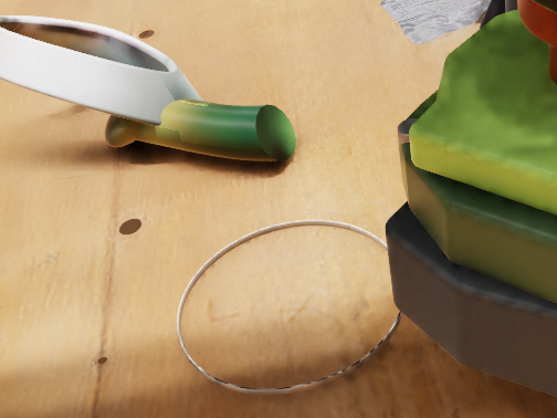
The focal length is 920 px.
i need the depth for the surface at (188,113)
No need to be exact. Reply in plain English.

Measured from the camera, the surface at (188,113) is 37 centimeters away.

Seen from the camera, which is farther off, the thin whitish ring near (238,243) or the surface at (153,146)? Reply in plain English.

In terms of distance to the camera, between the thin whitish ring near (238,243) and the surface at (153,146) the larger belongs to the surface at (153,146).

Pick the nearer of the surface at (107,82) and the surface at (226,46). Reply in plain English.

Comparing the surface at (107,82) and the surface at (226,46), the smaller distance from the camera belongs to the surface at (107,82).

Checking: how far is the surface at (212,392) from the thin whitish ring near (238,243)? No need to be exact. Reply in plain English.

A straight line from the surface at (212,392) to the thin whitish ring near (238,243) would be 7 centimeters long.

